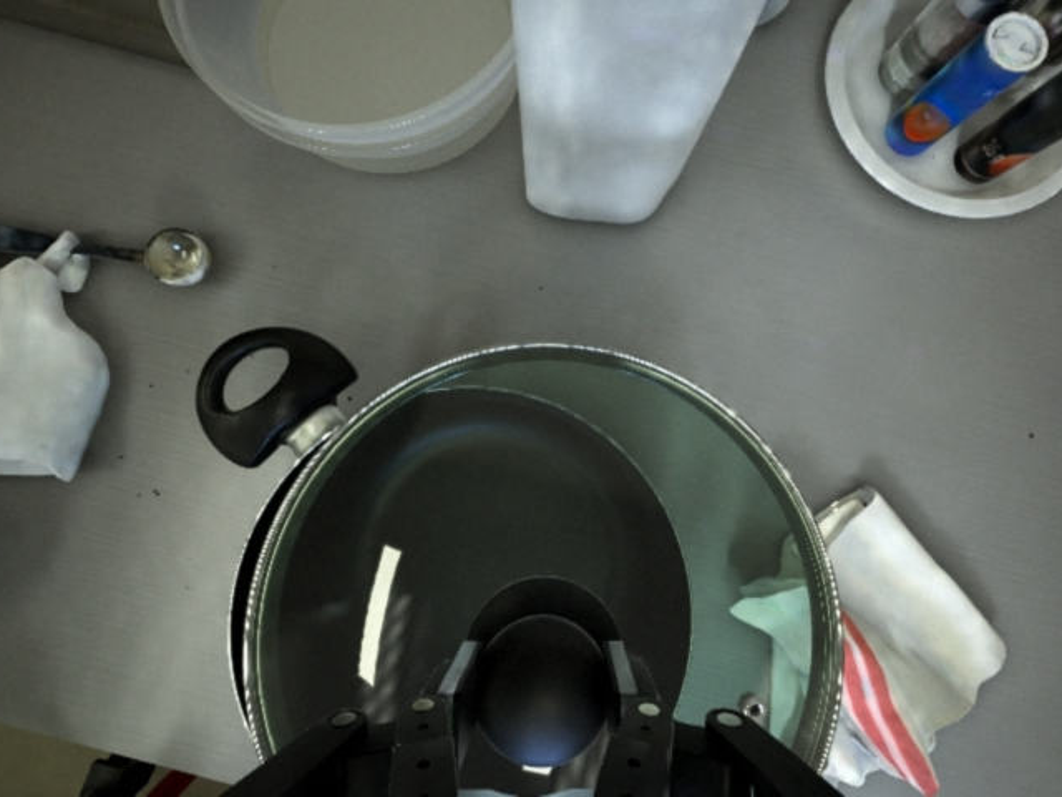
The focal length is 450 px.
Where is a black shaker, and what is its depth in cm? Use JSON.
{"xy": [1057, 98], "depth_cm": 30.0}
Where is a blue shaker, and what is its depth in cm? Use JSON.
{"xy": [959, 85], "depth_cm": 31.2}
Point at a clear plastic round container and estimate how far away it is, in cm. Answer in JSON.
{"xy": [467, 123], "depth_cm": 31.0}
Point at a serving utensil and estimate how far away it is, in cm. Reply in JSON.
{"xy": [181, 259], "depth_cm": 35.3}
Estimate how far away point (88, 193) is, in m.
0.361
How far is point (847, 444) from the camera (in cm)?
35.6
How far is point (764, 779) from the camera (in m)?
0.091
